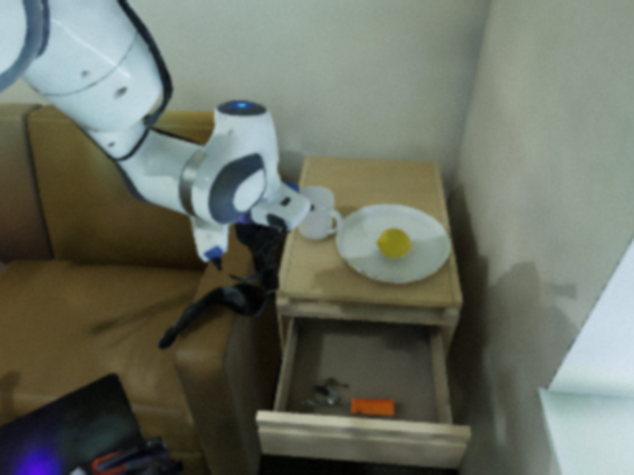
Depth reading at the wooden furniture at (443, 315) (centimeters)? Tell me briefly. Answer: 98.8 cm or so.
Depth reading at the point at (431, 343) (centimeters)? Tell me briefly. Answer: 108.7 cm or so.
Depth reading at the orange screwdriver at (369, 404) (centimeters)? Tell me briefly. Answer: 96.0 cm or so.
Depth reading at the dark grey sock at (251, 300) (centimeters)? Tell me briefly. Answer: 106.6 cm or so.
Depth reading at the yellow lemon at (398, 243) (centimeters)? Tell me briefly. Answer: 102.1 cm or so.
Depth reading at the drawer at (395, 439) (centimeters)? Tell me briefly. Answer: 86.4 cm or so.
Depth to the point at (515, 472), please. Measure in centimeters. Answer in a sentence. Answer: That's 88.1 cm.
